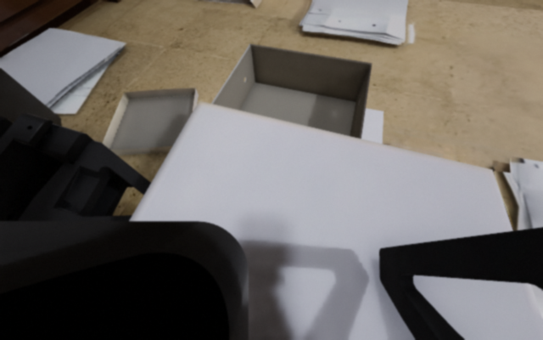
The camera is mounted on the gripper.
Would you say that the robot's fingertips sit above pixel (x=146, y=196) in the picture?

no

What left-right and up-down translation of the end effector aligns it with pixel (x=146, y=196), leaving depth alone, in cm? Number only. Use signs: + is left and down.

6.5, -2.9

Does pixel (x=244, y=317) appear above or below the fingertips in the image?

below

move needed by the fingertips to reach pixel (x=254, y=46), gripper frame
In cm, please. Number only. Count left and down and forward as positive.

2.7, -25.3, 25.4

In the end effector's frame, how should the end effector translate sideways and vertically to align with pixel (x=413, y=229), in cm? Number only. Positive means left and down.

-7.7, -1.1

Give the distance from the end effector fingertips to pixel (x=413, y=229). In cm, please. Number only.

8.0

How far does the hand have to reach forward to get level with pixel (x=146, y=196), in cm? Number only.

1.6

